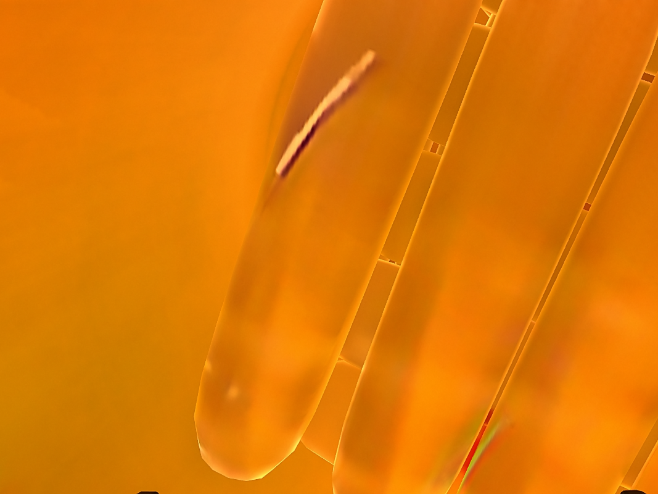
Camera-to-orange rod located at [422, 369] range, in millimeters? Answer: 256 millimeters.
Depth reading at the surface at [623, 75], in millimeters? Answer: 219 millimeters.
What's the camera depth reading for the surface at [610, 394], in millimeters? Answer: 237 millimeters.
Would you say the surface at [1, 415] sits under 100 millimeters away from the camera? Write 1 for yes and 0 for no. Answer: 0
